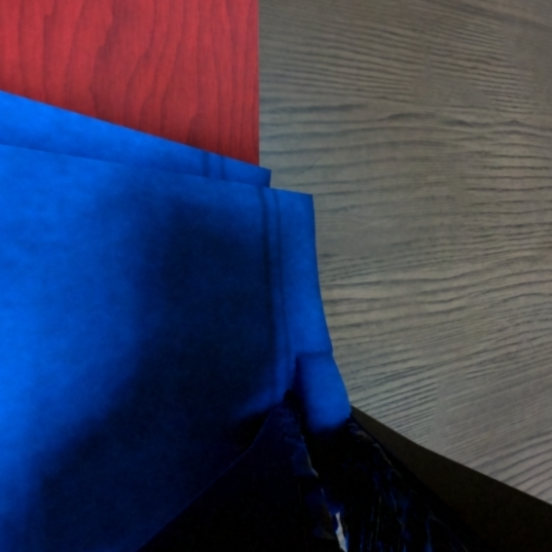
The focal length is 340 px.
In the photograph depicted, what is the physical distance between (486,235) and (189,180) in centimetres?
28.1

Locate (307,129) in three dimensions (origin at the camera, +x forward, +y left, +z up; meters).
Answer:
(0.220, -0.020, 0.093)

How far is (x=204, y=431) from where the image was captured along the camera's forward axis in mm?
76

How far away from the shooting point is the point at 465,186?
271 mm

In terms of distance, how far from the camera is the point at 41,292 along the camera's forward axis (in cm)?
5.6

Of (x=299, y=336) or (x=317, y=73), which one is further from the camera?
(x=317, y=73)

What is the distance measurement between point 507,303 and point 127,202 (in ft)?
1.056

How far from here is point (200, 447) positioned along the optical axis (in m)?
0.076

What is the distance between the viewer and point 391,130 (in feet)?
0.801

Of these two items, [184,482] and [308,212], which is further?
[308,212]

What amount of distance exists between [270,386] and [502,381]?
28.8 centimetres

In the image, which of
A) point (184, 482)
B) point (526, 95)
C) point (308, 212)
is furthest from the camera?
point (526, 95)

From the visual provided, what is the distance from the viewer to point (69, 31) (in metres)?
0.079

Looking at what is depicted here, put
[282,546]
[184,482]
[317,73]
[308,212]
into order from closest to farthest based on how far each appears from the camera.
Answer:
[282,546] → [184,482] → [308,212] → [317,73]

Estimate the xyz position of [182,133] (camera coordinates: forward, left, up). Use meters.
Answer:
(0.088, 0.024, 0.037)

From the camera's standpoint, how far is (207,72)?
0.091 meters

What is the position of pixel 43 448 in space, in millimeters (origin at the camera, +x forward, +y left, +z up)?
(57, 40, -30)

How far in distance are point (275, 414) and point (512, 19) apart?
14.87 inches

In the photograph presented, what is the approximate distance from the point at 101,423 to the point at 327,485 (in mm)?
51

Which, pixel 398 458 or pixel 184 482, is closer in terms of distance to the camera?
pixel 398 458

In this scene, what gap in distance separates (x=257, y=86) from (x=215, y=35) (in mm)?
16

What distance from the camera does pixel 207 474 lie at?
0.077 m

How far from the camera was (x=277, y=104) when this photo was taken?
0.697 ft
